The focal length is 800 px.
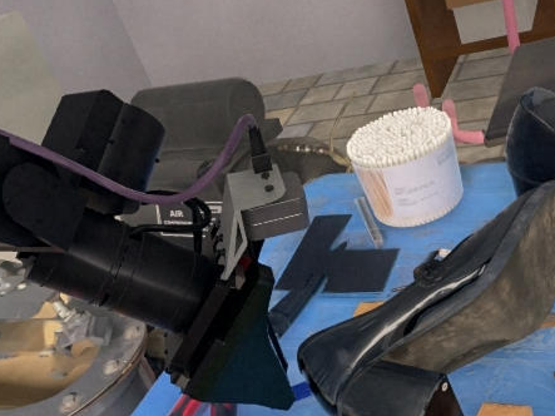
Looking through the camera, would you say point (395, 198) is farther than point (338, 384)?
Yes

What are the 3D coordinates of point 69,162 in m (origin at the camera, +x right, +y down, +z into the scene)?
(-0.117, -0.026, 0.454)

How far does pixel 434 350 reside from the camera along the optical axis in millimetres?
535

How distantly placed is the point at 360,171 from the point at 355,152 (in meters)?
0.019

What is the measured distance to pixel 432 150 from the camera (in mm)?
705

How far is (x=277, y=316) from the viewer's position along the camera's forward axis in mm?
688

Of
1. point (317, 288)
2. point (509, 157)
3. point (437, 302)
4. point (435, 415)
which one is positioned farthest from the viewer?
point (317, 288)

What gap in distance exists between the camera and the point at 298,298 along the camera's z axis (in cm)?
69.8

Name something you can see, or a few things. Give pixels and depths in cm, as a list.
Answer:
- black sheet [312,247]: 77.2 cm
- black shoe [372,375]: 51.1 cm

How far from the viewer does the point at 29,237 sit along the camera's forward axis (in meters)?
0.451

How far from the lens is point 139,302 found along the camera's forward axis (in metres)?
0.511

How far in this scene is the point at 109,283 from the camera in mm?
502

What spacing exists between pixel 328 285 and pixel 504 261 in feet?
0.722

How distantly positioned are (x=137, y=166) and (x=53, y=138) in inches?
2.17

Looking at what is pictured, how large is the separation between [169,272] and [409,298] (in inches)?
6.34

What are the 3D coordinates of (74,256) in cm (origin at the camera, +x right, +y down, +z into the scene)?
(-12.3, 2.9, 49.2)

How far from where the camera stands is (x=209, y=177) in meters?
0.447

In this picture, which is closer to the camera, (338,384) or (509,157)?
(338,384)
